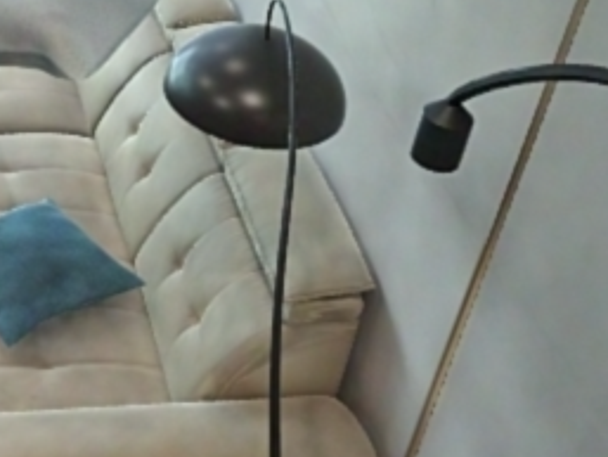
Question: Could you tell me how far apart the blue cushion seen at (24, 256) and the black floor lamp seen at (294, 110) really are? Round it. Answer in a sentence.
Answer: It comes to 1.3 m.

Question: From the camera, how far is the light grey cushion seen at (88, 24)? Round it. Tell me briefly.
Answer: Maybe 2.8 m.

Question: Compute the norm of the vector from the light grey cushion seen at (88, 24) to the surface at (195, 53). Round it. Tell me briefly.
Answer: Straight line: 0.4 m.

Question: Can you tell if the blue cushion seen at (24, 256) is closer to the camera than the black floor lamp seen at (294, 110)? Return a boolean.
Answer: false

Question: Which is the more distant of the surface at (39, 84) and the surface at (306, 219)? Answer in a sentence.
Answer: I think the surface at (39, 84).

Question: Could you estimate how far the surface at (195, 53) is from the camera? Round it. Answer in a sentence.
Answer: Its depth is about 2.5 m.

